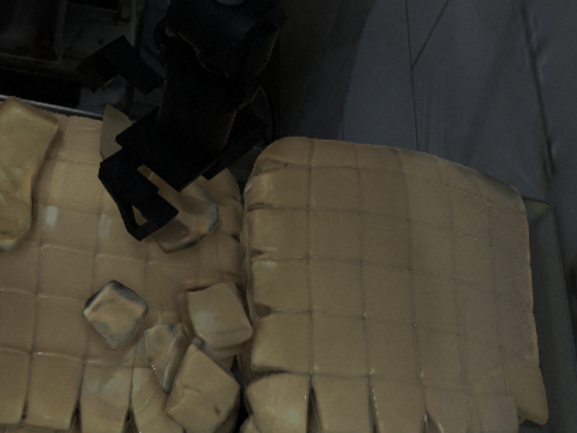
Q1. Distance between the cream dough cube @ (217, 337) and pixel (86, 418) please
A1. Roughly 11.5 cm.

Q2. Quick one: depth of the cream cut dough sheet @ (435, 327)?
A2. Roughly 87.5 cm.

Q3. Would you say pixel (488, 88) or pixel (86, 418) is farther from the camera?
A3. Pixel (488, 88).

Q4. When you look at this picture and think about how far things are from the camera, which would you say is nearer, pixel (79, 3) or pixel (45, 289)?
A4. Pixel (45, 289).

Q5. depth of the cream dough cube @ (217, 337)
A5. Roughly 84.6 cm.

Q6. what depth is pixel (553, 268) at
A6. Roughly 101.9 cm.

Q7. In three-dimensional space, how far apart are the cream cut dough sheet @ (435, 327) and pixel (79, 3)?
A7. Roughly 75.7 cm.

